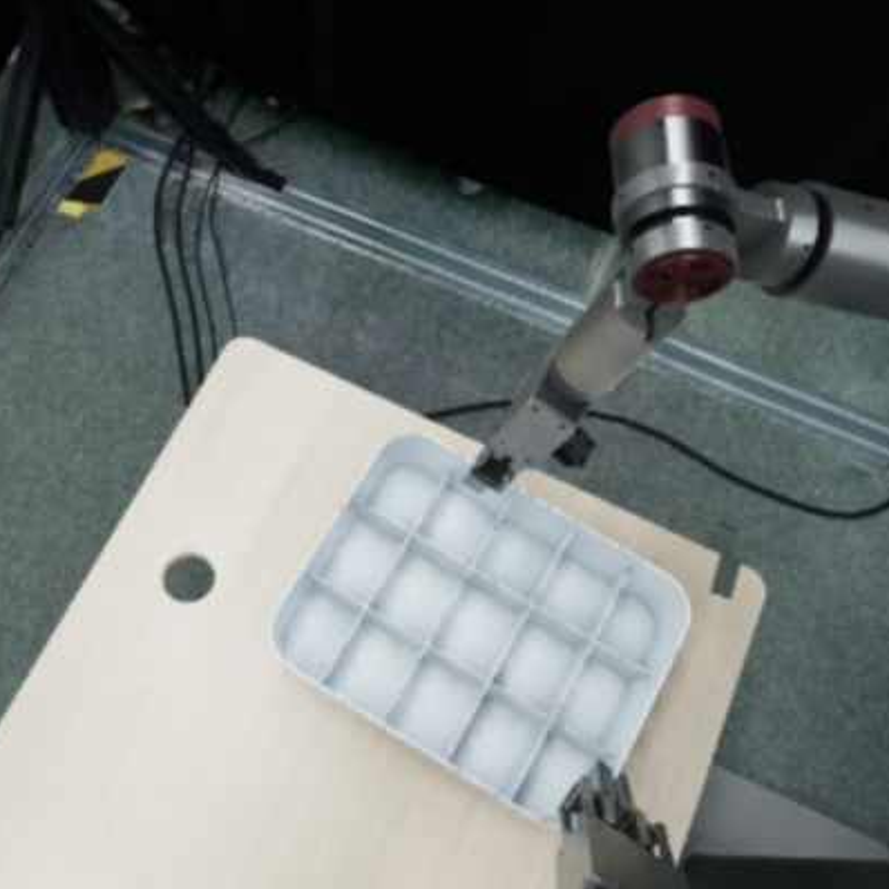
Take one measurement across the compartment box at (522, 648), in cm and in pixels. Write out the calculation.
Physical size ≈ 32.1 cm
Edge pixels: (326, 528), (642, 723)
Size in the image = sqrt((642 - 326)^2 + (723 - 528)^2) = 371 px
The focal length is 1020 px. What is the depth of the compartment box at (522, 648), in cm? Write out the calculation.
Depth = focal length * physical size / size in the image = 1020 * 32.1 / 371 = 88.3 cm
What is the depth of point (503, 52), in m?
1.556
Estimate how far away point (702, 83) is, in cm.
143.4
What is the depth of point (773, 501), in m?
1.695
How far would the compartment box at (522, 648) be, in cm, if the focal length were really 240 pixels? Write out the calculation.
Depth = focal length * physical size / size in the image = 240 * 32.1 / 371 = 20.8 cm
